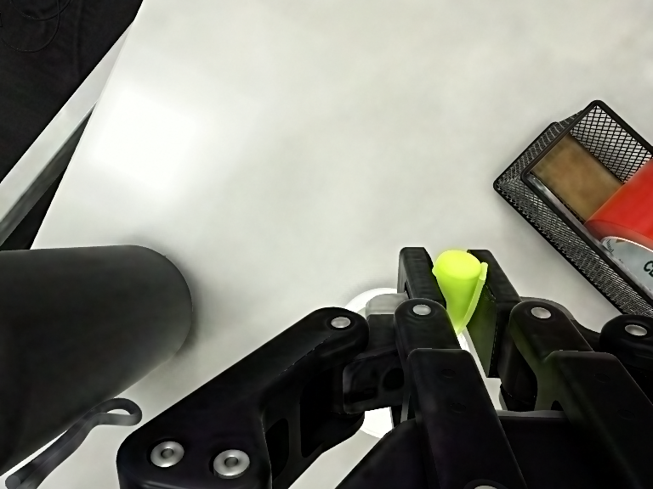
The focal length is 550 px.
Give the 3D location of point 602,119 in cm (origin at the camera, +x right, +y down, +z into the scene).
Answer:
(17.5, -8.0, 35.1)

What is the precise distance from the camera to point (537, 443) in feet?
0.29

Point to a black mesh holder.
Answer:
(550, 137)

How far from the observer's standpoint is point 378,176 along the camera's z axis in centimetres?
35.5

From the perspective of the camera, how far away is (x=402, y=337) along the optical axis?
0.11 metres

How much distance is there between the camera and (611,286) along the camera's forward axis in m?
0.32

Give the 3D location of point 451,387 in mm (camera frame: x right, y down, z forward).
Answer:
(20, 24, 91)

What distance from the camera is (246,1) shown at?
354 millimetres

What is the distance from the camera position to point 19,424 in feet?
0.56

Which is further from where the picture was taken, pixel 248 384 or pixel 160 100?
pixel 160 100

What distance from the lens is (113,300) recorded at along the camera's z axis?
246 millimetres

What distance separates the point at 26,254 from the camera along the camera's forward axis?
0.23 meters

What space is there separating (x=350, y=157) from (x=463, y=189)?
0.07 m

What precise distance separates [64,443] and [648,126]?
0.36m

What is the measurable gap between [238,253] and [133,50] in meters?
0.15

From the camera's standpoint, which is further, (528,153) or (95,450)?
(95,450)

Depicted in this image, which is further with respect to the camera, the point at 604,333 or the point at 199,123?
the point at 199,123

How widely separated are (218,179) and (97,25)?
128.1cm
